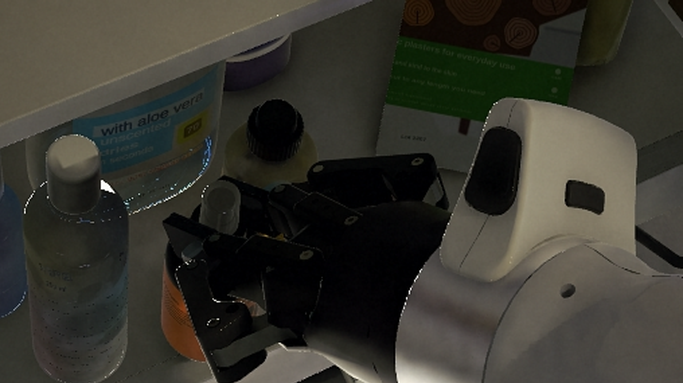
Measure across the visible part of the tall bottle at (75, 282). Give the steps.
True size ≈ 4.7 cm
Opposite edges: (26, 282), (128, 282)
Size in the image = 128 - 26 = 102 px
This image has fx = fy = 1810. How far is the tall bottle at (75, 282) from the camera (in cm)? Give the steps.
Depth = focal length · true size / size in the image = 1810 · 4.7 / 102 = 83.4 cm
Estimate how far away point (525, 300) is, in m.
0.616
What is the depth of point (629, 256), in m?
0.636
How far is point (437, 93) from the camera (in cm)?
97.7
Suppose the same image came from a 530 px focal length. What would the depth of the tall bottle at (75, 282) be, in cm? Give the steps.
Depth = focal length · true size / size in the image = 530 · 4.7 / 102 = 24.4 cm
